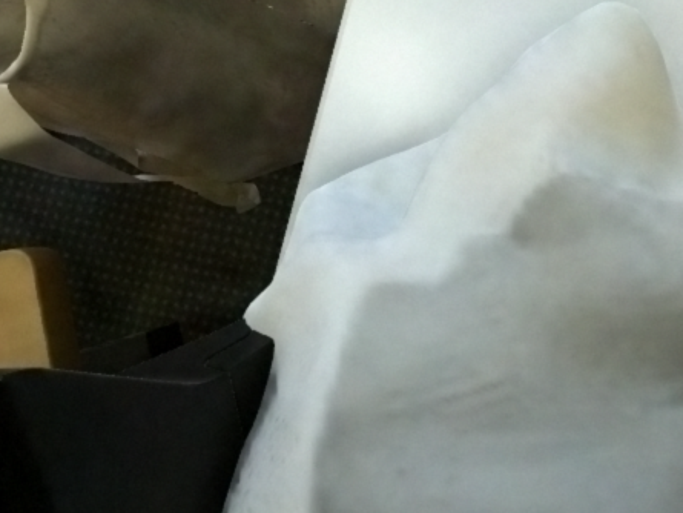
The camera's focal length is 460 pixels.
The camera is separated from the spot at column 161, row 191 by 1.3 m.
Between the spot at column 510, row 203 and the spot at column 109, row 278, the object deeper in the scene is the spot at column 109, row 278.
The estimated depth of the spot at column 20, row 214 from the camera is 1.4 m.
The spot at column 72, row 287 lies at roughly 1.4 m from the camera.
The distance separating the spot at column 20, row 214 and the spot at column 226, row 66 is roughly 1.3 m.
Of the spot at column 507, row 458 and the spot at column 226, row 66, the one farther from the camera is the spot at column 226, row 66.
